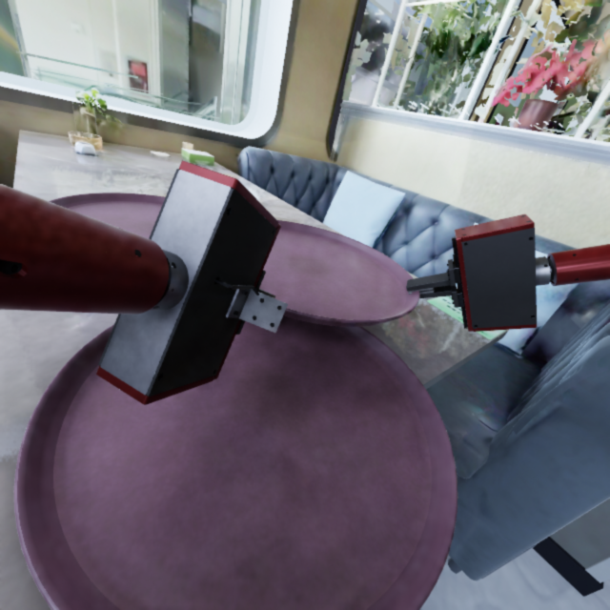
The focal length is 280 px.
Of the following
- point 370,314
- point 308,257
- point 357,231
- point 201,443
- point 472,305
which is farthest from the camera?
point 357,231

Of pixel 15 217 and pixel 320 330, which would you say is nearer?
pixel 15 217

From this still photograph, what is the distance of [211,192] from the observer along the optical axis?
0.568 feet

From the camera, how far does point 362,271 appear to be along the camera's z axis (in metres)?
0.500

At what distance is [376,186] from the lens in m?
1.489

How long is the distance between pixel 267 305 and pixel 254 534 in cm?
15.9

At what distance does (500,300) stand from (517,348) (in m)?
0.847

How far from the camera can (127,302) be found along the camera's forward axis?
136 millimetres

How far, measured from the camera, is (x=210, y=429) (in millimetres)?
239

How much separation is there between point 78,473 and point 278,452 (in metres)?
0.139

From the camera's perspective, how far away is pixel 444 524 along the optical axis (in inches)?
8.10

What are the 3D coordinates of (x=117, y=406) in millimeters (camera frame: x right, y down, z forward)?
(-156, 85, 237)

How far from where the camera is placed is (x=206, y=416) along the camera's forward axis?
0.249 meters

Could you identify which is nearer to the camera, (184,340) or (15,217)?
(15,217)

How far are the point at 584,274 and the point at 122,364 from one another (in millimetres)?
486

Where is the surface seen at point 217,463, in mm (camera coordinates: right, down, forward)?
(-67, 121, 218)

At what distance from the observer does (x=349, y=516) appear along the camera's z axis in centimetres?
20.8
